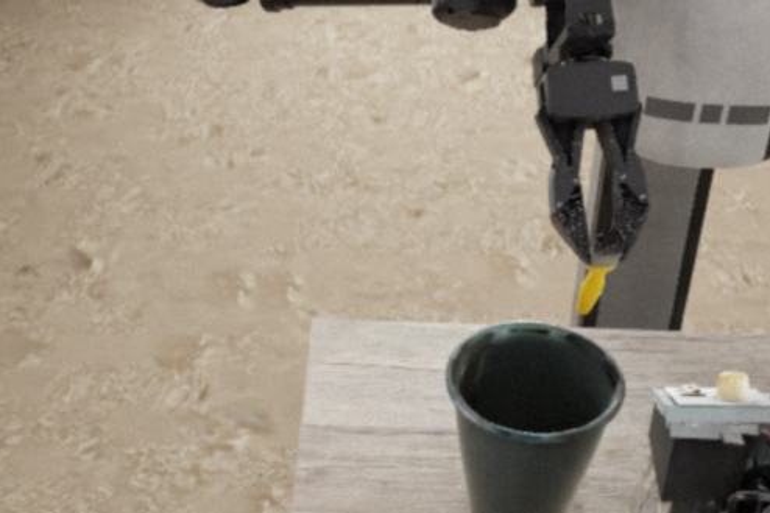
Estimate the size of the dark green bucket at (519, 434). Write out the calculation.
Real span ≈ 21.1 cm
Opposite edges: (470, 511), (562, 327)
Span in pixels = √((562 - 470)² + (511 - 327)²) = 206 px
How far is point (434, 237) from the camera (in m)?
3.047
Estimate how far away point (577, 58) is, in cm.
115.9
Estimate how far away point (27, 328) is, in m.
2.712
